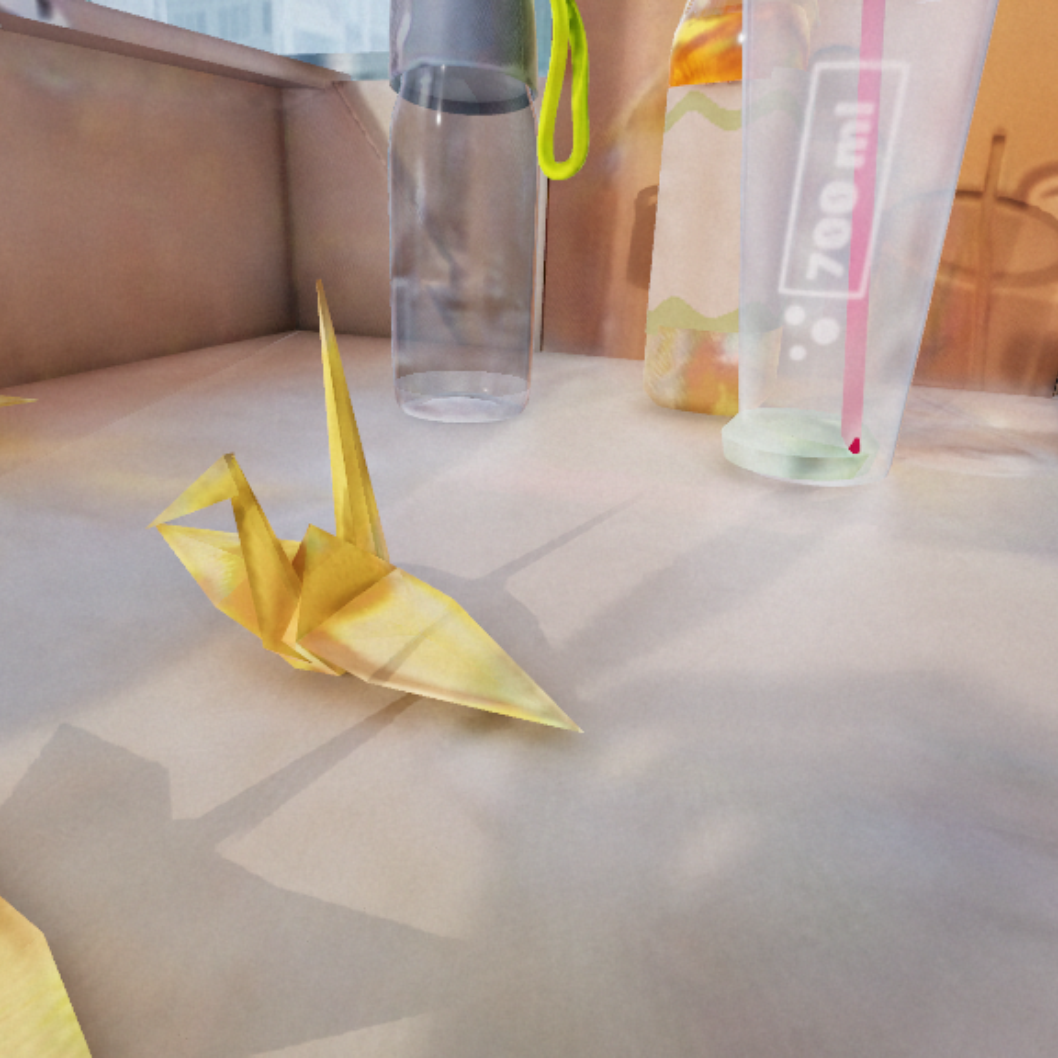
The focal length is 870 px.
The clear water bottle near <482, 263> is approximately 6 cm in width.
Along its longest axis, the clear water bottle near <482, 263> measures 14 cm.
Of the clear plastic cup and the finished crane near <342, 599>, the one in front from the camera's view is the finished crane.
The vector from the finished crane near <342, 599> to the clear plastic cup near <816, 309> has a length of 19 cm.
